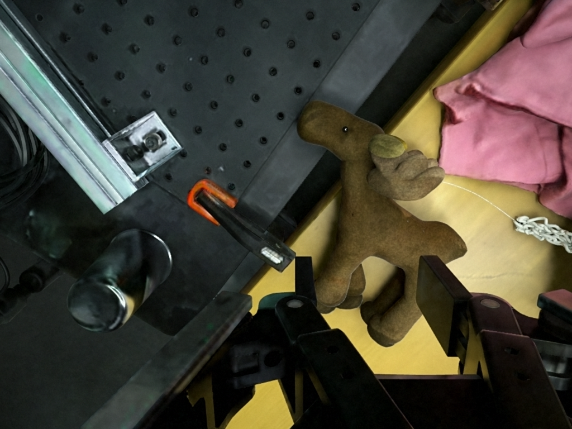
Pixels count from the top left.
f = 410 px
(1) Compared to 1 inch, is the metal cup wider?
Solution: yes
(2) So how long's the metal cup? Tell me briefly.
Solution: 4.2 inches, roughly.
